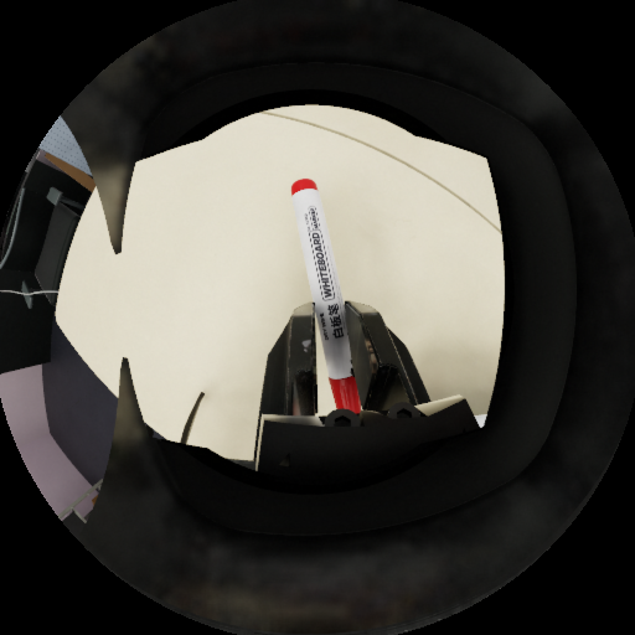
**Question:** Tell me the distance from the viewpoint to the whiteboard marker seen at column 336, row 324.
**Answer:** 4.1 in

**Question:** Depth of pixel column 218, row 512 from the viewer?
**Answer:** 0.5 in

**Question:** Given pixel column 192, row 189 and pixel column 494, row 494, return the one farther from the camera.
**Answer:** Pixel column 192, row 189

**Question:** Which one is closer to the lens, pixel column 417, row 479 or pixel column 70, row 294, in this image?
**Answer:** Pixel column 417, row 479

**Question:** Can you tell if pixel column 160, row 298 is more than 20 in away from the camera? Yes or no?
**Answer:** No

